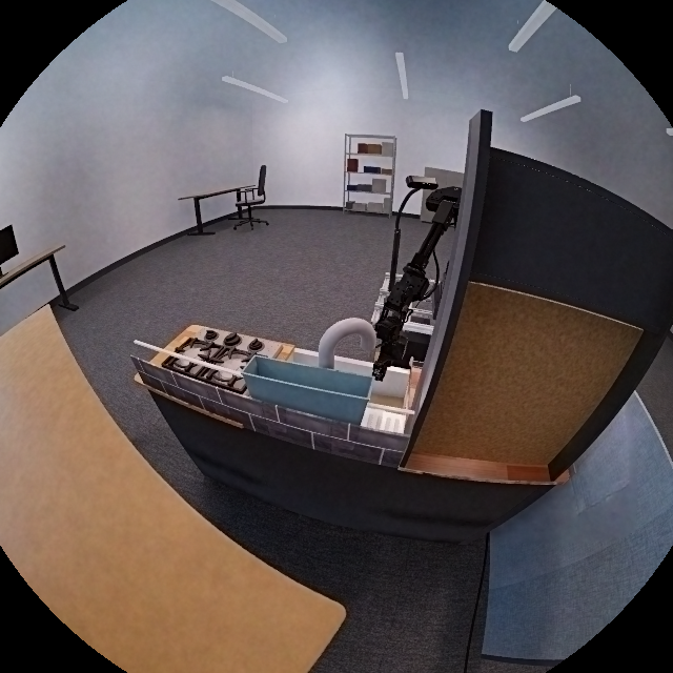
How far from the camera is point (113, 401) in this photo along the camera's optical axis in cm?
113.8

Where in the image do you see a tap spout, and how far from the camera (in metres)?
(331, 341), 0.420 metres

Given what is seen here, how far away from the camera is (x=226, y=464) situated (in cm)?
71.2

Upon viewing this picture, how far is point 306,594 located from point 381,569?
74.5 centimetres

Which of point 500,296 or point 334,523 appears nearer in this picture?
point 500,296

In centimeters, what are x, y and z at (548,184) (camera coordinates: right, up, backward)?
(19.7, 14.2, -17.2)

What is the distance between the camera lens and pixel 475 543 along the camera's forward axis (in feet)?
2.21

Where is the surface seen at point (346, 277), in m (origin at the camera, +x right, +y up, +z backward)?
(0.093, 0.552, -2.495)

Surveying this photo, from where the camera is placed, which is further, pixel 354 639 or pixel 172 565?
pixel 354 639

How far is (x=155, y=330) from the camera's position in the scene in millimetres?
1717

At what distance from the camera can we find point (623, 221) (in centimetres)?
15.1

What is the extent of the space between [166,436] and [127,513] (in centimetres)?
104.7

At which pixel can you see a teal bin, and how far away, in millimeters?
(341,390), 449 millimeters

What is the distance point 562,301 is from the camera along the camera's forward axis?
8.88 inches

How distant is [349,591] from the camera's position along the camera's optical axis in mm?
577

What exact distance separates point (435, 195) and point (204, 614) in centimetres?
73.8

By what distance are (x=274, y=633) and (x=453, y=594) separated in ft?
2.75

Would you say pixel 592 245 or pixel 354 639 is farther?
pixel 354 639

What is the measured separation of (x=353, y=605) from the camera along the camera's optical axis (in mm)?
536
